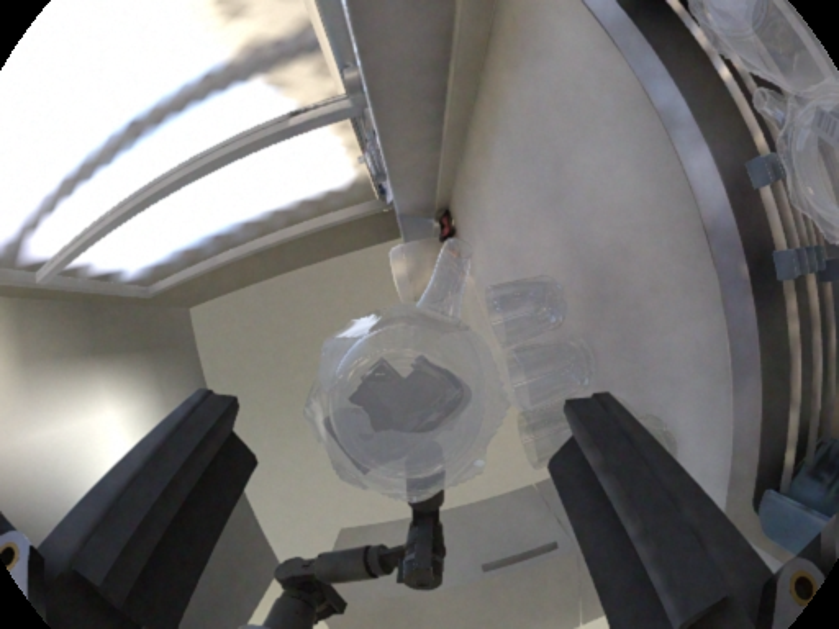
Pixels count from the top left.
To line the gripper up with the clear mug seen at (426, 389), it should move 0.007 metres to the right and 0.001 metres up.
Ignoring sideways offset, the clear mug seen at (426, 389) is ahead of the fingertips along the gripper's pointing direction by 0.010 metres.
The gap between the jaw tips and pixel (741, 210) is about 0.192 metres.
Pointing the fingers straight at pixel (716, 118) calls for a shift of 0.172 metres to the right and 0.119 metres up.
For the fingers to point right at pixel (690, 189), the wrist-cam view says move up.
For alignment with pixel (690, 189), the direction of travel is right.
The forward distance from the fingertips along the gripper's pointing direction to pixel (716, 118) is 0.069 metres.
